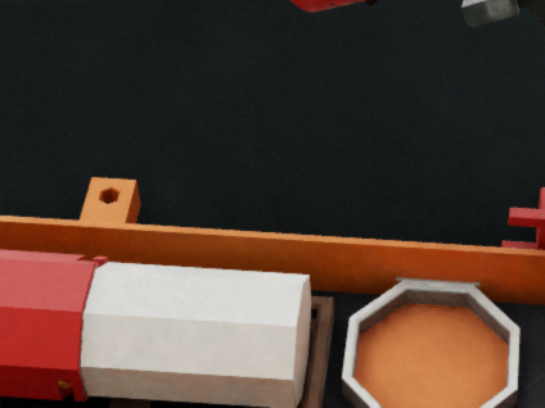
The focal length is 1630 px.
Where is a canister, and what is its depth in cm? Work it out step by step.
Location: (215, 312)
Edges: (82, 327), (308, 342)
Size in the image = sqrt((308 - 82)**2 + (342 - 327)**2) = 226 px
Physical size ~ 8.1 cm
Depth = focal length * physical size / size in the image = 1630 * 8.1 / 226 = 58.4 cm
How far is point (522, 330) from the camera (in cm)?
64.0
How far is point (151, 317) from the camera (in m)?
0.577
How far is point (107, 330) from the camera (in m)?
0.577
